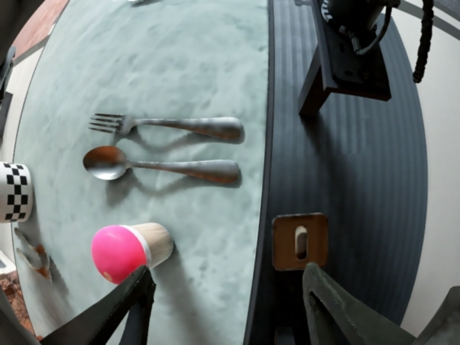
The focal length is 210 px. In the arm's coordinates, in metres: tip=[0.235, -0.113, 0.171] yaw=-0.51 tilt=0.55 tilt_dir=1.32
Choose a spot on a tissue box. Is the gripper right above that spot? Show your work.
Tissue box: at (300, 229)
Where the gripper would land: (245, 232)
Offset right in the image ~ 0.098 m
Offset up in the image ~ -0.047 m
Image right, in the arm's axes = (cos(yaw), sin(yaw)) = (cos(-0.51), sin(-0.51)) = (0.873, -0.488)
Image up, in the arm's axes = (-sin(yaw), cos(yaw)) = (0.488, 0.873)
Move = offset right * image right + offset up * image up = 0.098 * (0.873, -0.488) + (-0.047) * (0.488, 0.873) = (0.063, -0.089) m
Target = tip + move = (0.235, -0.113) + (0.063, -0.089) = (0.298, -0.202) m
Length of the move = sqrt(0.063**2 + (-0.089)**2) = 0.109 m
Lined up (within 0.02 m)? 0.109 >= 0.02, so no
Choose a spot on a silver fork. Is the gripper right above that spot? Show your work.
Silver fork: at (204, 126)
Where the gripper would land: (245, 232)
Offset right in the image ~ -0.039 m
Offset up in the image ~ 0.107 m
Image right, in the arm's axes = (cos(yaw), sin(yaw)) = (cos(-0.51), sin(-0.51)) = (0.873, -0.488)
Image up, in the arm's axes = (-sin(yaw), cos(yaw)) = (0.488, 0.873)
Move = offset right * image right + offset up * image up = -0.039 * (0.873, -0.488) + 0.107 * (0.488, 0.873) = (0.018, 0.112) m
Target = tip + move = (0.235, -0.113) + (0.018, 0.112) = (0.253, -0.001) m
Length of the move = sqrt(0.018**2 + 0.112**2) = 0.113 m
Lined up (within 0.02 m)? 0.113 >= 0.02, so no
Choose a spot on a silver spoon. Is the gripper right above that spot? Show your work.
Silver spoon: at (108, 162)
Where the gripper would land: (245, 232)
Offset right in the image ~ -0.163 m
Offset up in the image ~ 0.076 m
Image right, in the arm's axes = (cos(yaw), sin(yaw)) = (cos(-0.51), sin(-0.51)) = (0.873, -0.488)
Image up, in the arm's axes = (-sin(yaw), cos(yaw)) = (0.488, 0.873)
Move = offset right * image right + offset up * image up = -0.163 * (0.873, -0.488) + 0.076 * (0.488, 0.873) = (-0.105, 0.146) m
Target = tip + move = (0.235, -0.113) + (-0.105, 0.146) = (0.130, 0.033) m
Length of the move = sqrt((-0.105)**2 + 0.146**2) = 0.180 m
Lined up (within 0.02 m)? 0.180 >= 0.02, so no
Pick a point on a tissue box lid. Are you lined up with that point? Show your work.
Tissue box lid: at (286, 250)
Where the gripper would land: (245, 232)
Offset right in the image ~ 0.067 m
Offset up in the image ~ -0.087 m
Image right, in the arm's axes = (cos(yaw), sin(yaw)) = (cos(-0.51), sin(-0.51)) = (0.873, -0.488)
Image up, in the arm's axes = (-sin(yaw), cos(yaw)) = (0.488, 0.873)
Move = offset right * image right + offset up * image up = 0.067 * (0.873, -0.488) + (-0.087) * (0.488, 0.873) = (0.016, -0.109) m
Target = tip + move = (0.235, -0.113) + (0.016, -0.109) = (0.251, -0.222) m
Length of the move = sqrt(0.016**2 + (-0.109)**2) = 0.110 m
Lined up (within 0.02 m)? 0.110 >= 0.02, so no
